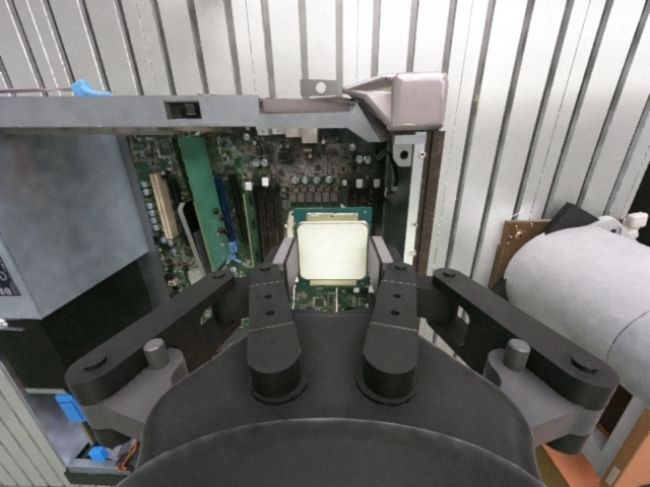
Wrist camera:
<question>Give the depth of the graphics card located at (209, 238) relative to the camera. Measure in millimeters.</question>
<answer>Roughly 303 millimeters.</answer>
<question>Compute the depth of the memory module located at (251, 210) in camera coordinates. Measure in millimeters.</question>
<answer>Roughly 333 millimeters.</answer>
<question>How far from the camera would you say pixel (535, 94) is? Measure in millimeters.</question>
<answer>Roughly 308 millimeters.</answer>
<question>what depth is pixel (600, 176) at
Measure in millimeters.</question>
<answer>Roughly 340 millimeters.</answer>
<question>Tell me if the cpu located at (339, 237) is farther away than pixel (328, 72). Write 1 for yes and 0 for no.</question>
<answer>0</answer>
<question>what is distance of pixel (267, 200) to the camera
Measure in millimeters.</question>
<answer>Roughly 339 millimeters.</answer>
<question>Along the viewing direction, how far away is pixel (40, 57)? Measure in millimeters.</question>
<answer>Roughly 309 millimeters.</answer>
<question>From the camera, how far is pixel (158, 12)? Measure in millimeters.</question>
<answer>Roughly 300 millimeters.</answer>
